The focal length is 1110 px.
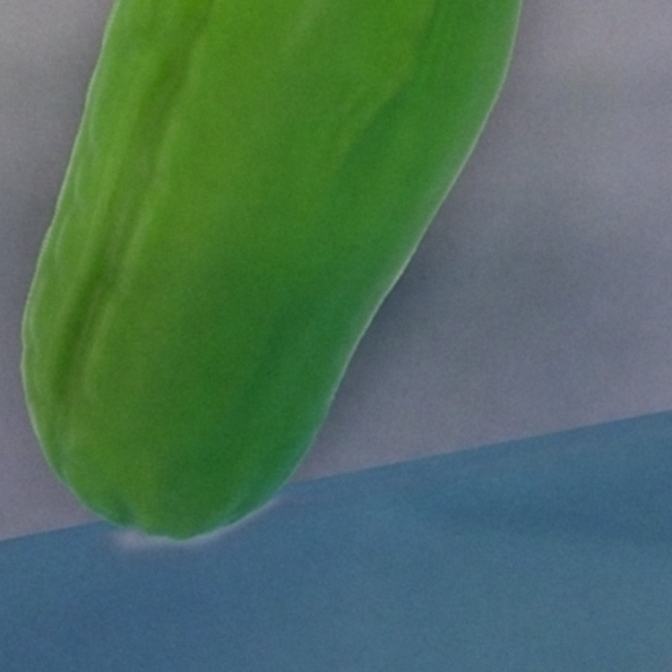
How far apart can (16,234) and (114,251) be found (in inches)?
2.21

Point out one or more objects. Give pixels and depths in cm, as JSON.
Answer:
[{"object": "green bitter melon", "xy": [227, 168], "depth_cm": 12.6}]

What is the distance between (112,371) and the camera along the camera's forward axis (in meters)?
0.14

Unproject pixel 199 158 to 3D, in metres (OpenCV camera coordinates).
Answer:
(-0.016, -0.020, 0.126)

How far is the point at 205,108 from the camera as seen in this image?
124 millimetres

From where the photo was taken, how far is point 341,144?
0.407 feet

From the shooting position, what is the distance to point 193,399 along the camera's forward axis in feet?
0.48

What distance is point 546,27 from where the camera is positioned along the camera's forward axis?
16.4 cm

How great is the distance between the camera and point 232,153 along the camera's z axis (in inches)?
4.91

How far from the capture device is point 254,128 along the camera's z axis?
0.12m

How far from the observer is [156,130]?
0.423 feet

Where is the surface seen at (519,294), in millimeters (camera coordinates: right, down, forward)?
(32, -7, 190)
